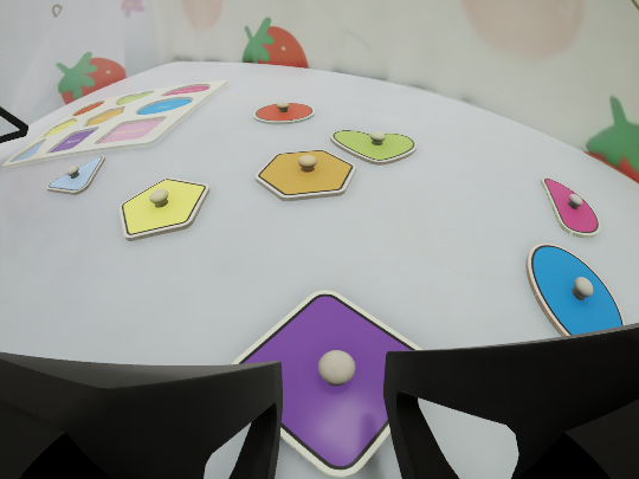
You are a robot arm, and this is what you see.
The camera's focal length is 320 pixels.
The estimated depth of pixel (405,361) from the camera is 65 mm.
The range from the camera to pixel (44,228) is 182 mm.
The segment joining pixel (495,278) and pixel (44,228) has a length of 313 mm.
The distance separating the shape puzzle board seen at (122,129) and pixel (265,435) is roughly 382 mm.
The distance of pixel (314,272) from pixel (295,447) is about 83 mm.
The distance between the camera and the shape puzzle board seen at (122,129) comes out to 315 mm.
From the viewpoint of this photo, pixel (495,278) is 150 mm away.
